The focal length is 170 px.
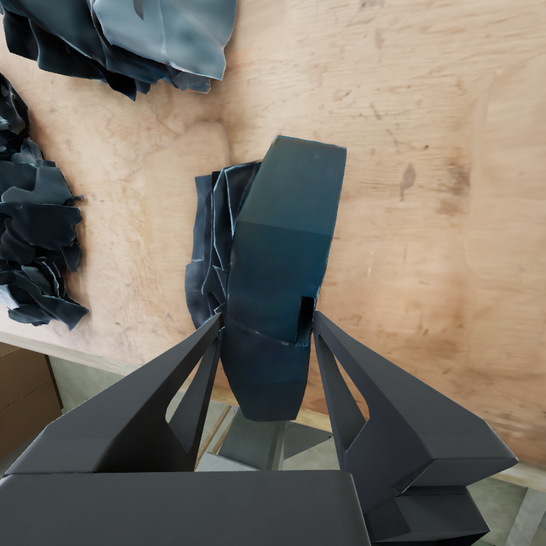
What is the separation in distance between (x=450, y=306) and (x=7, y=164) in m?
0.486

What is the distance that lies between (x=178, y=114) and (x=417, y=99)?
192 mm

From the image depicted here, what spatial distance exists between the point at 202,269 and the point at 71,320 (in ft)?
0.861

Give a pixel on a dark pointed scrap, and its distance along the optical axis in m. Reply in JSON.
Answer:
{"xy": [72, 317], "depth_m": 0.262}

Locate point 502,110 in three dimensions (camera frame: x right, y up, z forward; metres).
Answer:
(0.144, 0.102, 0.107)

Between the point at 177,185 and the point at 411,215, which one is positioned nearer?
the point at 411,215

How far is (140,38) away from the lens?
0.104 meters

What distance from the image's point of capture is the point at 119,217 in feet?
0.676

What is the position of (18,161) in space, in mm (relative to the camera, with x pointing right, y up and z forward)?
(-309, 136, 207)

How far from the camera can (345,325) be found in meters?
0.168

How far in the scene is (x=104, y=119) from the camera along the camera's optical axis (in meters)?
0.179

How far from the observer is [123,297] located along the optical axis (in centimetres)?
24.0

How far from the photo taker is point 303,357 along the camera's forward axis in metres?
0.114

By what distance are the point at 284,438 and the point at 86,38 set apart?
904mm

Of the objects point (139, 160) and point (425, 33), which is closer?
point (425, 33)

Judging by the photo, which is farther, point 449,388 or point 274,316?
point 449,388

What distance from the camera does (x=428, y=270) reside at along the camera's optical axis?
13.9 centimetres

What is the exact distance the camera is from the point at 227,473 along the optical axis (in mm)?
33
